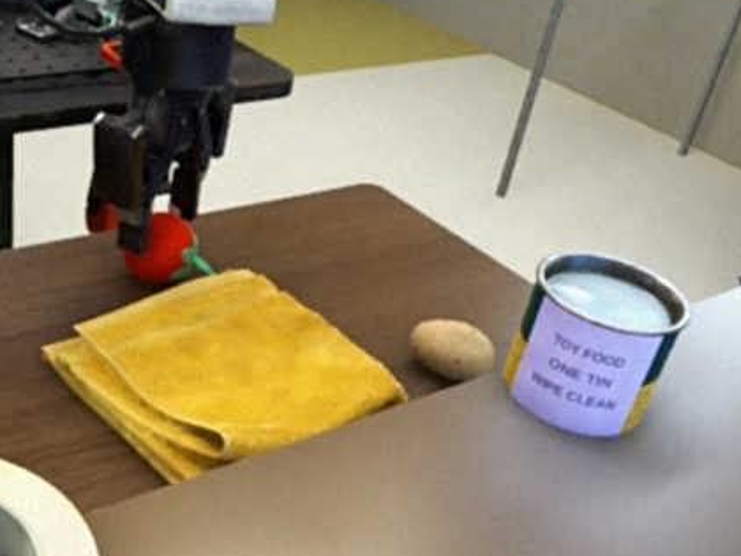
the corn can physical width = 2.4 inches
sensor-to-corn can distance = 17.2 inches
